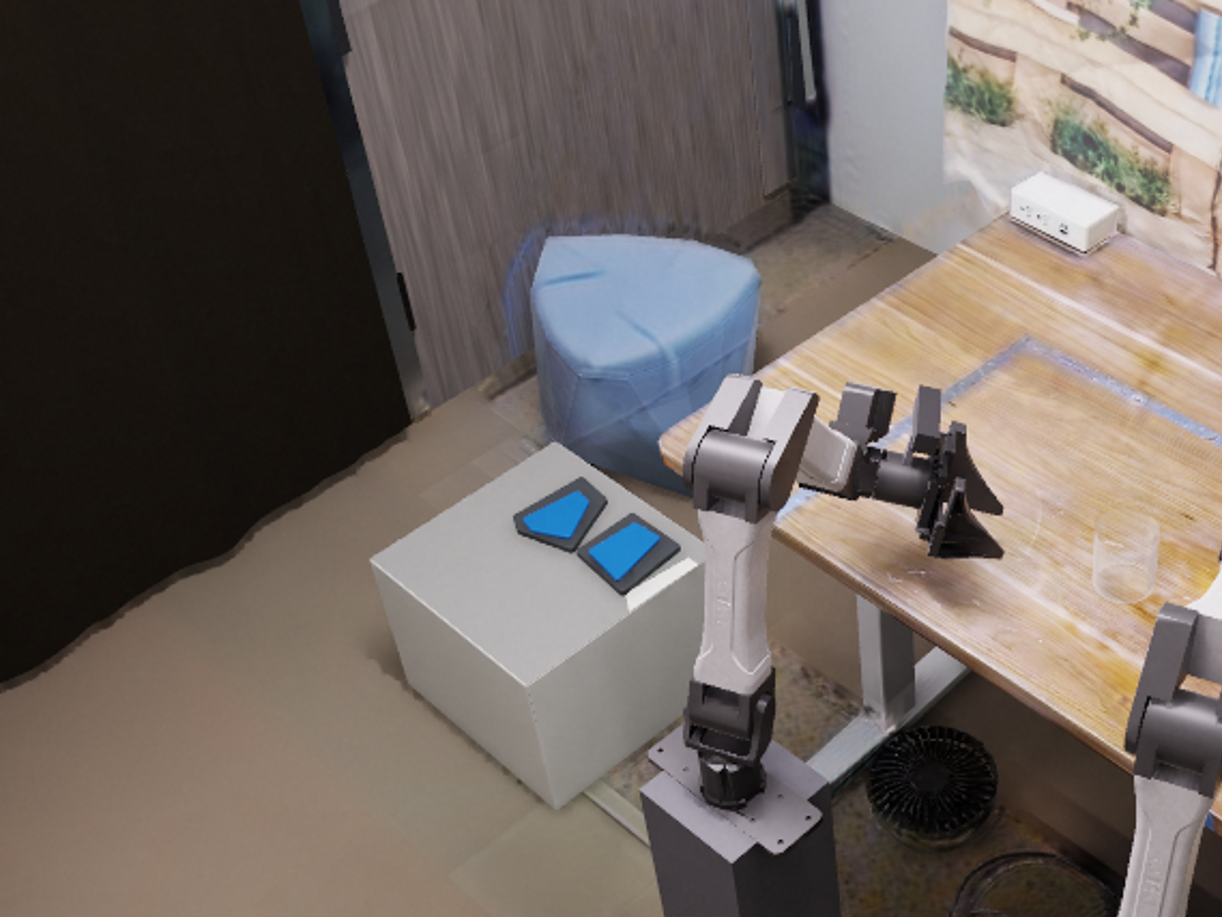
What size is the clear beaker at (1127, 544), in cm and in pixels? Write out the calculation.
Actual size ≈ 11.4 cm
Edges: (1127, 500), (1127, 603)
Size in the image = 603 − 500 = 103 px
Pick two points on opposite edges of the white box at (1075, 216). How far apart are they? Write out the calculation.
Actual size ≈ 15.4 cm
Edges: (1014, 186), (1112, 235)
Size in the image = √((1112 − 1014)² + (235 − 186)²) = 110 px
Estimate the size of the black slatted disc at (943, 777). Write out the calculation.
Actual size ≈ 21.4 cm
Edges: (888, 833), (980, 741)
Size in the image = √((980 − 888)² + (833 − 741)²) = 130 px
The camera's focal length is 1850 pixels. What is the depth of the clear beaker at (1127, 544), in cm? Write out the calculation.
Depth = focal length × actual size ÷ size in the image = 1850 × 11.4 ÷ 103 = 204.8 cm
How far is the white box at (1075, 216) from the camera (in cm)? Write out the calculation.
Depth = focal length × actual size ÷ size in the image = 1850 × 15.4 ÷ 110 = 259.0 cm
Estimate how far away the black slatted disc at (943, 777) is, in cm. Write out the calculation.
Depth = focal length × actual size ÷ size in the image = 1850 × 21.4 ÷ 130 = 304.5 cm
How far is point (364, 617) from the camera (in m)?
3.357
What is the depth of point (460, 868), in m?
2.933
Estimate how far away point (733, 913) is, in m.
1.918
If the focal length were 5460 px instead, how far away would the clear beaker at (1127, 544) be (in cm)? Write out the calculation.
Depth = focal length × actual size ÷ size in the image = 5460 × 11.4 ÷ 103 = 604.3 cm
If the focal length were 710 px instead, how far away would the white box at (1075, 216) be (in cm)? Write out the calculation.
Depth = focal length × actual size ÷ size in the image = 710 × 15.4 ÷ 110 = 99.4 cm
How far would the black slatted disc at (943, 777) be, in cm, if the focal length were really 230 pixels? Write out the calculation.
Depth = focal length × actual size ÷ size in the image = 230 × 21.4 ÷ 130 = 37.9 cm
